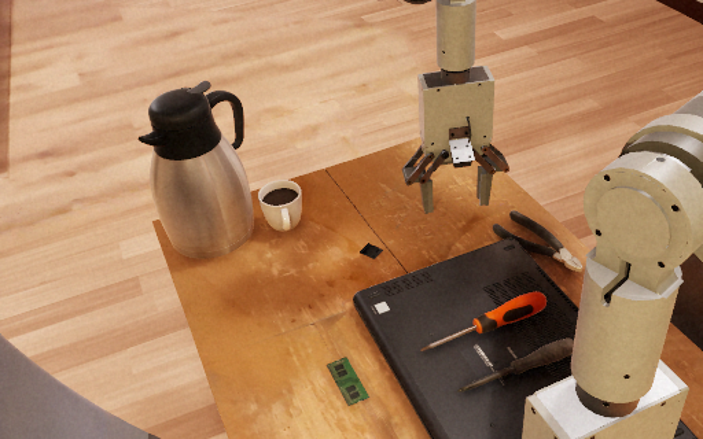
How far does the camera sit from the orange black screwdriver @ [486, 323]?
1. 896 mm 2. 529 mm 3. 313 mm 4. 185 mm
1
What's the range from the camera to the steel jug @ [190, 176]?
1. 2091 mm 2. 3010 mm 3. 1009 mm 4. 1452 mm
3
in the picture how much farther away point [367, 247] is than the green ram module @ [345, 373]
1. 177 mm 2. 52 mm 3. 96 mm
1
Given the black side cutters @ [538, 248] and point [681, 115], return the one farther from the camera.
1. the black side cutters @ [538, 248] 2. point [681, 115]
1
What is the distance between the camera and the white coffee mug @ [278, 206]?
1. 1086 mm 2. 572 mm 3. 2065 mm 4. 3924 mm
1
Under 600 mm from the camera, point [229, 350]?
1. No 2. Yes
1
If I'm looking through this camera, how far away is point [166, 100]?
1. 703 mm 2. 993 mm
2
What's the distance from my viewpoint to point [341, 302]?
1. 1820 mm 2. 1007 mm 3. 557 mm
2
